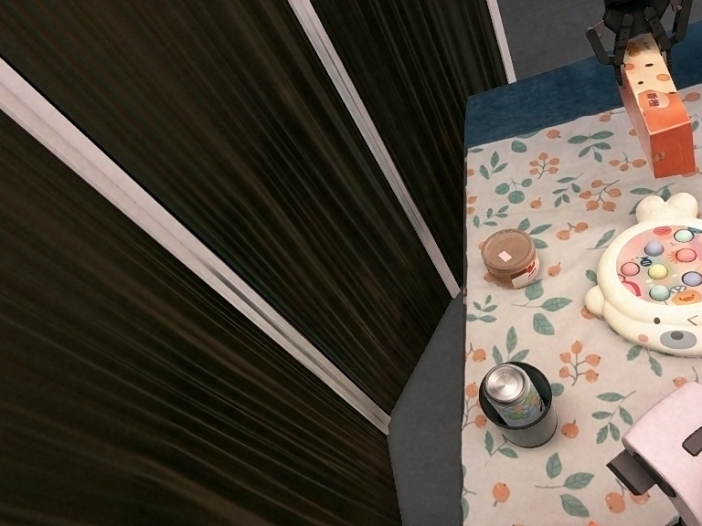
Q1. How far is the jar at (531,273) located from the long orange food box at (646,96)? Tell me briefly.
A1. Close to 30.3 centimeters.

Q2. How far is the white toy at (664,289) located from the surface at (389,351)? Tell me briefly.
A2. Close to 93.7 centimeters.

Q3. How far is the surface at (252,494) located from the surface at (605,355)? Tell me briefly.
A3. Close to 60.2 centimeters.

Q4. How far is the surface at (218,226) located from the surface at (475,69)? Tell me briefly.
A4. Close to 86.1 centimeters.

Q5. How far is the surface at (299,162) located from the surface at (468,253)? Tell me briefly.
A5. Close to 43.1 centimeters.

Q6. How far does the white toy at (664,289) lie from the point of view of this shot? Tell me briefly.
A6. The white toy at (664,289) sits about 65.3 centimeters away.

